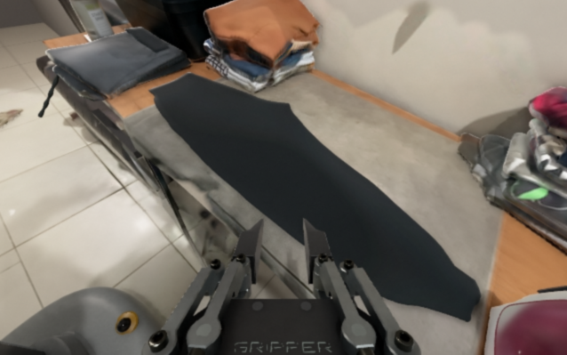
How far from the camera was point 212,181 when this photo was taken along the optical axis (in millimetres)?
342

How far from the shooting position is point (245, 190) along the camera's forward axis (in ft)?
1.09

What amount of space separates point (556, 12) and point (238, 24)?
50.6 centimetres

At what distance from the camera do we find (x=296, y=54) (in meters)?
0.53

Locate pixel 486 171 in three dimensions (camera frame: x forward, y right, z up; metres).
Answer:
(0.379, 0.355, 0.011)

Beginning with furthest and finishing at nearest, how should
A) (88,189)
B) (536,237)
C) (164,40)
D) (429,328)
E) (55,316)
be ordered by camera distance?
1. (88,189)
2. (55,316)
3. (164,40)
4. (536,237)
5. (429,328)

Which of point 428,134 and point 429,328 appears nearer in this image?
point 429,328

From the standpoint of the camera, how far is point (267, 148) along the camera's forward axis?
0.39m

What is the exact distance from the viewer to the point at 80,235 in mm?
1167

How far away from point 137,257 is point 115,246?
0.14 meters

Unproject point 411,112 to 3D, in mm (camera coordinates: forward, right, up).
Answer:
(503, 296, 151)

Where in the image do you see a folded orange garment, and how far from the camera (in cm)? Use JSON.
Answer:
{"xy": [227, 26], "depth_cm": 44.6}

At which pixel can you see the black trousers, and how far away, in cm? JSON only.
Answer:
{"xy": [363, 227], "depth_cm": 31.0}

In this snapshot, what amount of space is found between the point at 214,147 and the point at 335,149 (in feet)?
0.72

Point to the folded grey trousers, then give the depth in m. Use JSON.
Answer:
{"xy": [131, 48], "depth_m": 0.495}

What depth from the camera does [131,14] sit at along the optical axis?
586 mm

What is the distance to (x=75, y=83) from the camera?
0.45 m

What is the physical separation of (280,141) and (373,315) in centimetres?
34.6

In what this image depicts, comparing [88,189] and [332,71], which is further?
[88,189]

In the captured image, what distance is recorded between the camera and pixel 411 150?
0.42 m
